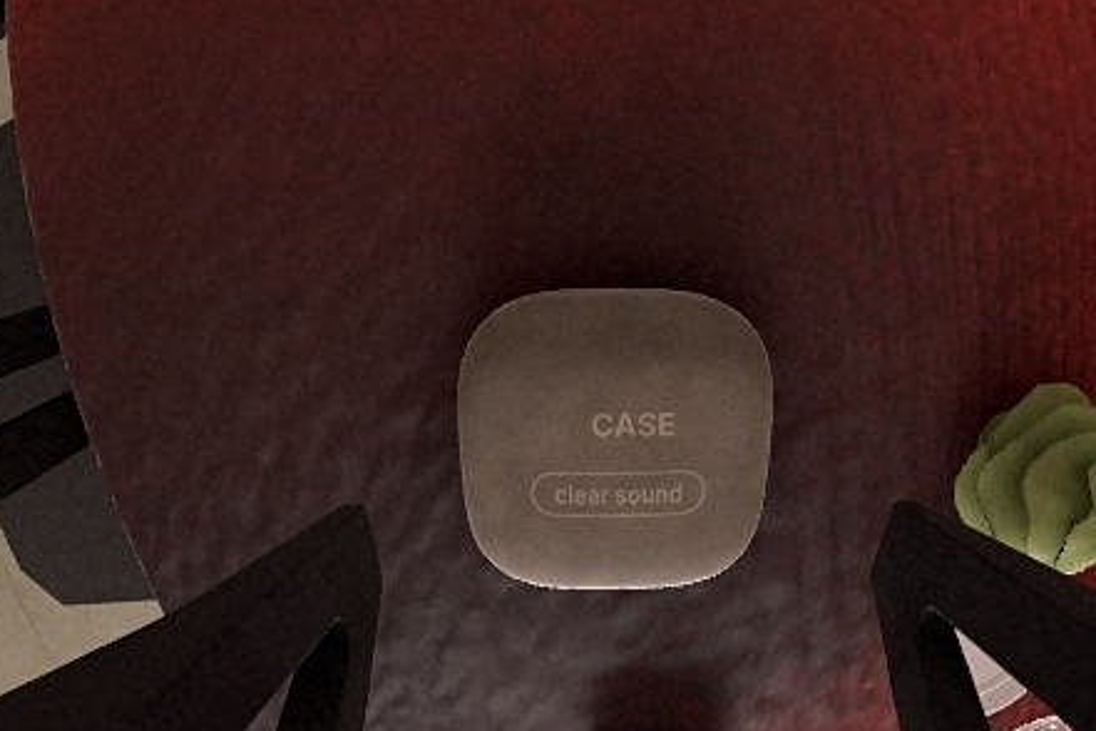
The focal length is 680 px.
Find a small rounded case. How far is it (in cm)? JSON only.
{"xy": [592, 394], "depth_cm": 9.6}
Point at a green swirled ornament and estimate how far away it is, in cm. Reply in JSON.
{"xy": [1022, 468], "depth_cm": 10.5}
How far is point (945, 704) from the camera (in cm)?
6.6
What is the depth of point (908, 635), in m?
0.074
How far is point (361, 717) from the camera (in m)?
0.074
